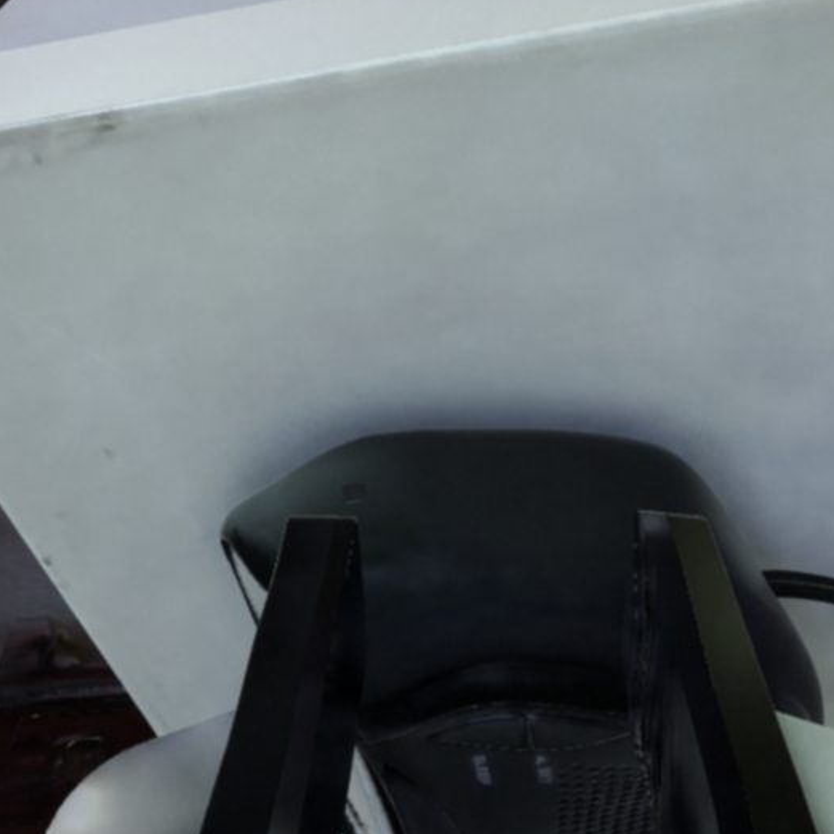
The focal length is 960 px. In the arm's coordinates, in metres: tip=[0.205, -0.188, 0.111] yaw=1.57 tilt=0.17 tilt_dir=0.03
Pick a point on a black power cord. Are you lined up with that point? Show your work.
Black power cord: pixel (807, 591)
Where the gripper would land: (477, 235)
Gap right in the image ~ 0.063 m
Gap up in the image ~ -0.065 m
Image right, in the arm's axes = (cos(yaw), sin(yaw)) = (cos(1.57), sin(1.57)) = (0.001, 1.000)
Image up, in the arm's axes = (-sin(yaw), cos(yaw)) = (-1.000, 0.001)
Move = gap right * image right + gap up * image up = 0.063 * (0.001, 1.000) + (-0.065) * (-1.000, 0.001) = (0.065, 0.063) m
New position = tip + move = (0.205, -0.188) + (0.065, 0.063) = (0.270, -0.125) m
Distance to move = sqrt(0.065**2 + 0.063**2) = 0.091 m
Lined up (within 0.02 m)? 0.091 >= 0.02, so no
